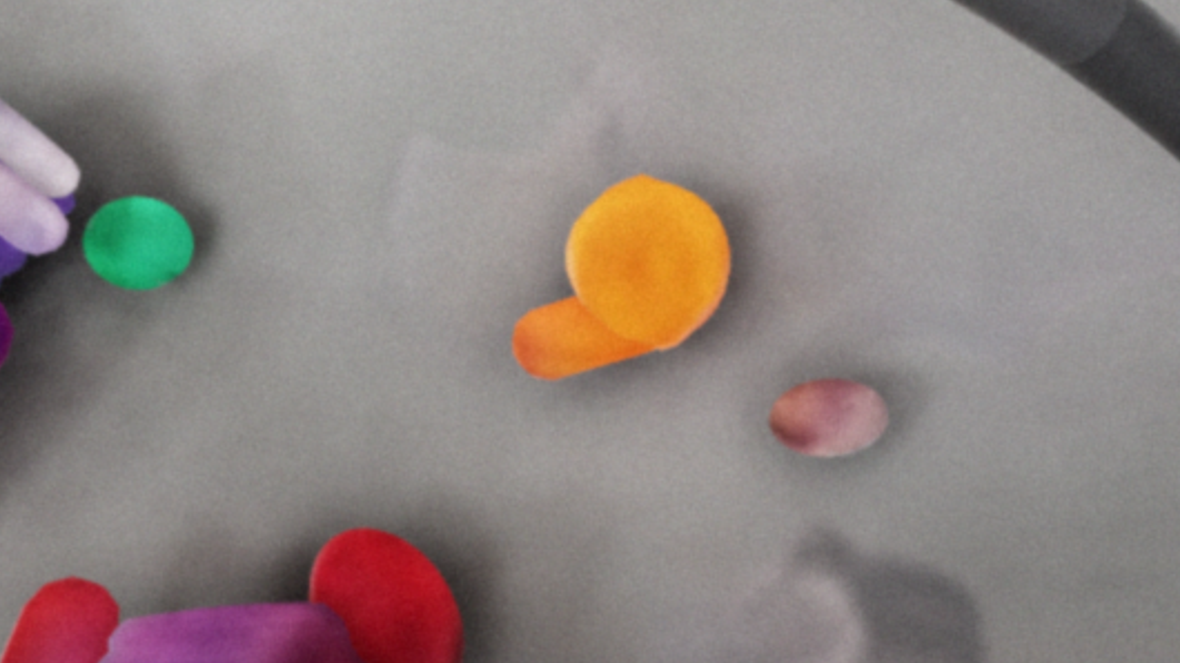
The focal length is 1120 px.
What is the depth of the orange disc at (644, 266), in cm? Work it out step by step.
Real span: about 2.1 cm
Edges: (583, 371), (689, 191)
Span in pixels = sqrt((689 - 583)^2 + (371 - 191)^2) = 209 px
Distance from the camera = focal length * real span / span in pixels = 1120 * 2.1 / 209 = 11.3 cm
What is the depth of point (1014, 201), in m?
0.114
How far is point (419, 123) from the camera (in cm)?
13.1
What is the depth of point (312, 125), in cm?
13.4
